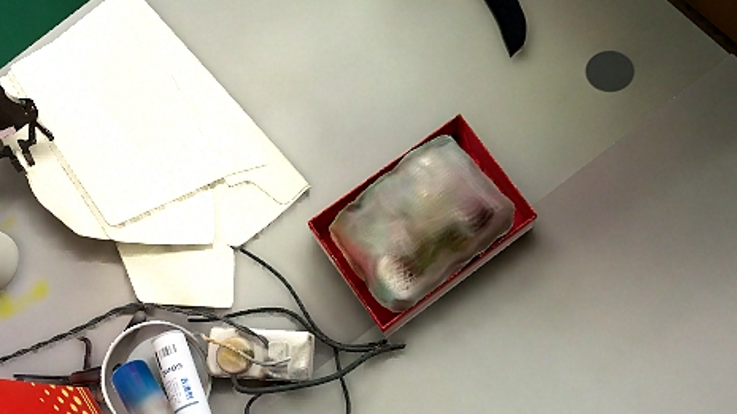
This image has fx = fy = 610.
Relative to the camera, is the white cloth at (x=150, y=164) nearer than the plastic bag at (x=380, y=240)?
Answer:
No.
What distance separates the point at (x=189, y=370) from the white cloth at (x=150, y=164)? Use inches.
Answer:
Approx. 11 inches.
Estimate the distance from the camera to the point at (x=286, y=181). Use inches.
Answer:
Approx. 30 inches.
